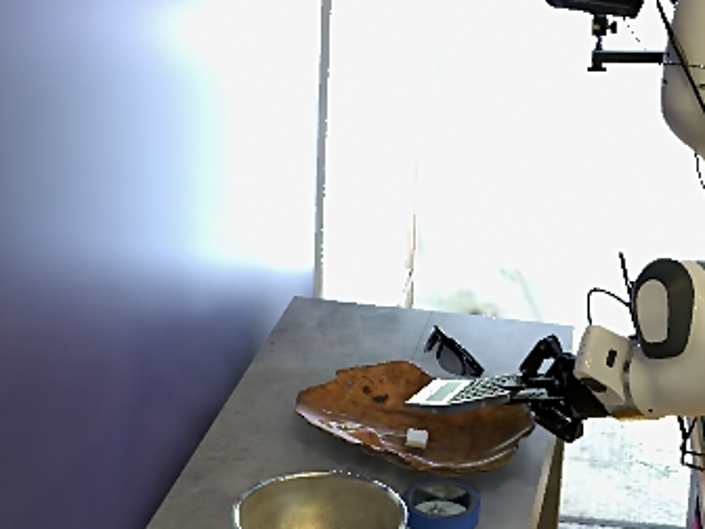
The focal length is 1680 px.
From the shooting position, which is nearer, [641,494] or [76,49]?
[76,49]

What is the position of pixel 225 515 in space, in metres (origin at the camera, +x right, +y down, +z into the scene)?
(-0.153, 0.302, 2.045)

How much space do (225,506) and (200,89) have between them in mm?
515

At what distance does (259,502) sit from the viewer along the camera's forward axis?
6.433 ft

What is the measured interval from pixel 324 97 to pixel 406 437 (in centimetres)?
84.9

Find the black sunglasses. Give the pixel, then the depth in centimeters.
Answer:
(454, 351), 241.2 centimeters

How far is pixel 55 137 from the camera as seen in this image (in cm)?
159.5

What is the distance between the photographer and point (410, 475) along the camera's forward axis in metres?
2.142

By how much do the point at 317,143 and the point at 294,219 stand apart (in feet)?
0.621

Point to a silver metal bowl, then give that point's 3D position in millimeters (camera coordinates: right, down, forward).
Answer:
(330, 513), at (-26, 293, 1992)

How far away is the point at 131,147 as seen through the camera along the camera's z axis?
183.4 centimetres

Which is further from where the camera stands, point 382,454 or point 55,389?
point 382,454

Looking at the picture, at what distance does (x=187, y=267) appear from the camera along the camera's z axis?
212.5cm

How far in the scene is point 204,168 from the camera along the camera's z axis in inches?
84.88

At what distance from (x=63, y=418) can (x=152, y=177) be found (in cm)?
34.0

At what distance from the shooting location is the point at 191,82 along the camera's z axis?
2.053 m

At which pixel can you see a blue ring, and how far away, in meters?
[468, 496], 2.040 meters

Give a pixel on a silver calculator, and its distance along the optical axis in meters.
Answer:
(462, 399), 2.078 meters

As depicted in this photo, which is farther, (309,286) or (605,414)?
(309,286)

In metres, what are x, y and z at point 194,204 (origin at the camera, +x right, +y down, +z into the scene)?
(-0.199, -0.075, 2.123)

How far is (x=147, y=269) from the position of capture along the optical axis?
194.9 centimetres
